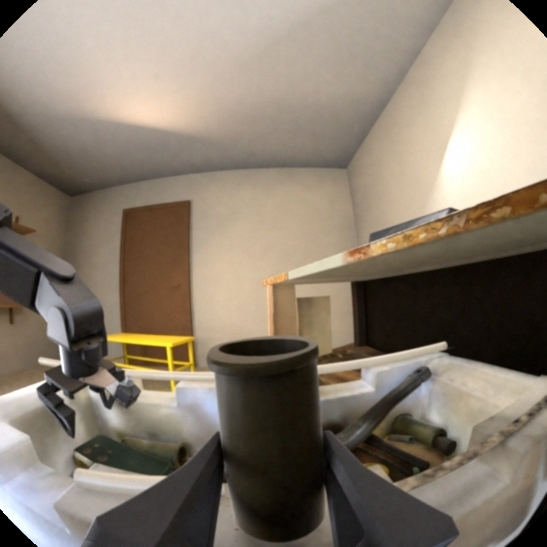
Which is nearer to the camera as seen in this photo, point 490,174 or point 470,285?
point 470,285

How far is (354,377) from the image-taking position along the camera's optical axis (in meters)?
0.689

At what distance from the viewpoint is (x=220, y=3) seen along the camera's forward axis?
83.0cm

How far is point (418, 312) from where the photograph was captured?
1.028 meters

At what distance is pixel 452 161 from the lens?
121.1 cm

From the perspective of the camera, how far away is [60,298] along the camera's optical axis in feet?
0.729

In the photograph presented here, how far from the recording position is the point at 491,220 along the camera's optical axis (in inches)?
8.69

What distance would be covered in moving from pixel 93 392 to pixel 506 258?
1.204 m

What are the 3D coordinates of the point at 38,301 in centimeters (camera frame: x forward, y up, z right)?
(23.0, -3.7, -32.0)

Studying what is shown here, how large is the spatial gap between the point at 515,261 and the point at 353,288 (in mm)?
952

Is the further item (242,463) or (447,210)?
(447,210)

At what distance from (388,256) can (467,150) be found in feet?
4.314

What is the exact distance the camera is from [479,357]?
2.240 ft

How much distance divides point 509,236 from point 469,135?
1287 millimetres

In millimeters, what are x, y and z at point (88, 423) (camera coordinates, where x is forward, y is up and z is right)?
(313, -280, -344)

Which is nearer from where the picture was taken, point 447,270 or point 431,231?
point 431,231

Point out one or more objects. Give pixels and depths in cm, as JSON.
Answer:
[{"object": "dark gray wrench", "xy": [377, 417], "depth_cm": 30.7}, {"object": "long thin tube", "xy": [352, 364], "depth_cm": 40.1}, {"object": "mottled beige flat strip", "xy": [406, 484], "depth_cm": 10.5}]

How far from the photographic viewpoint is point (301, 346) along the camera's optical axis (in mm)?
109
